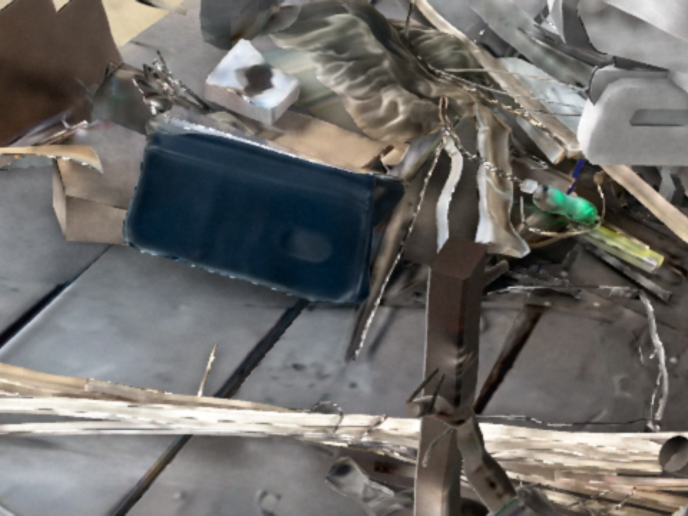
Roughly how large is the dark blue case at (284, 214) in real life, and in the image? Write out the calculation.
True size ≈ 18.2 cm
Edges: (139, 172), (372, 240)
Size in pixels = √((372 − 139)² + (240 − 172)²) = 243 px
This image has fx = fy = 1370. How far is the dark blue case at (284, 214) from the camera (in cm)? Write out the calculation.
Depth = focal length × true size / size in pixels = 1370 × 18.2 / 243 = 102.6 cm
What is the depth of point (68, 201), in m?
1.017
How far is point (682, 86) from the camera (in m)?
1.037
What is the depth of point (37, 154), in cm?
101.7
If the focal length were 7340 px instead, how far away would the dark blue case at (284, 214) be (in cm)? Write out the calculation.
Depth = focal length × true size / size in pixels = 7340 × 18.2 / 243 = 549.7 cm
